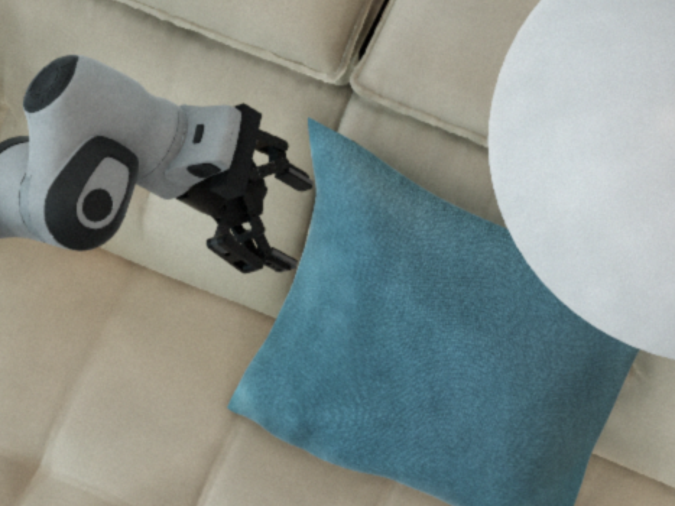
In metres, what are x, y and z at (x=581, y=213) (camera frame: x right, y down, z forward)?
(0.191, -0.031, 1.698)

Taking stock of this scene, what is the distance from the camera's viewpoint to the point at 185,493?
2.580 meters

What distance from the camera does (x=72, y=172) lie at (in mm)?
2037

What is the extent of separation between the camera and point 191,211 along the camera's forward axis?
2556mm

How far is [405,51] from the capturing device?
7.657 feet

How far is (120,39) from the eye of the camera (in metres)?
2.465

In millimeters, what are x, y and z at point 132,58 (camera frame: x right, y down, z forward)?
(-234, -221, 2466)

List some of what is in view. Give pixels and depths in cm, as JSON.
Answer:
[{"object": "blue cushion", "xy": [450, 307], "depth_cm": 232.6}]

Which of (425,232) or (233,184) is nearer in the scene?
(233,184)

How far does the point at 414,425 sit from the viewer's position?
2.399 meters

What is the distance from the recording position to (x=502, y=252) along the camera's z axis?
2.310 meters

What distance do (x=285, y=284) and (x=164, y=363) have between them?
0.596 feet

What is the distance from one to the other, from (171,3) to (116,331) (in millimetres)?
462

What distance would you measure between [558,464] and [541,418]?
0.092 metres

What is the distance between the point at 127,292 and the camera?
2.671m

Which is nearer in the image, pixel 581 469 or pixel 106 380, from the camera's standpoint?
pixel 581 469

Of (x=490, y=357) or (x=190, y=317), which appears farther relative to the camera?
(x=190, y=317)

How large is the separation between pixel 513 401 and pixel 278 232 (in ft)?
1.211
